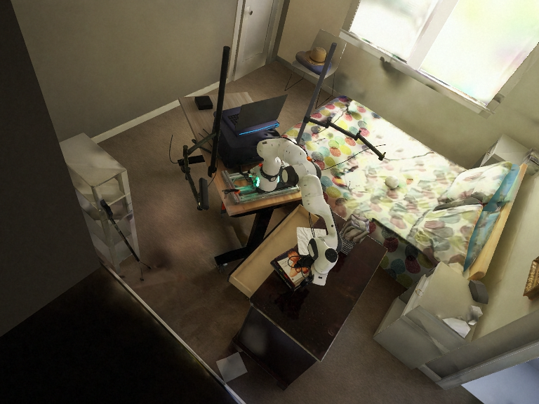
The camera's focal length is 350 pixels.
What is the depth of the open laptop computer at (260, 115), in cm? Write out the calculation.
True size: about 40.1 cm
Edges: (226, 124), (281, 110)
Apparent size = sqrt((281 - 226)^2 + (124 - 110)^2) = 57 px
Distance = focal length * true size / apparent size = 350 * 40.1 / 57 = 246.2 cm
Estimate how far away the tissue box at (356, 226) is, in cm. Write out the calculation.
True size: about 16.1 cm
Edges: (352, 241), (360, 216)
Apparent size = sqrt((360 - 352)^2 + (241 - 216)^2) = 26 px
Distance = focal length * true size / apparent size = 350 * 16.1 / 26 = 216.7 cm
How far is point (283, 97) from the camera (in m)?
2.311
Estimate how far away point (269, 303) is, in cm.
189.5
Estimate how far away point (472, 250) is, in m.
2.686
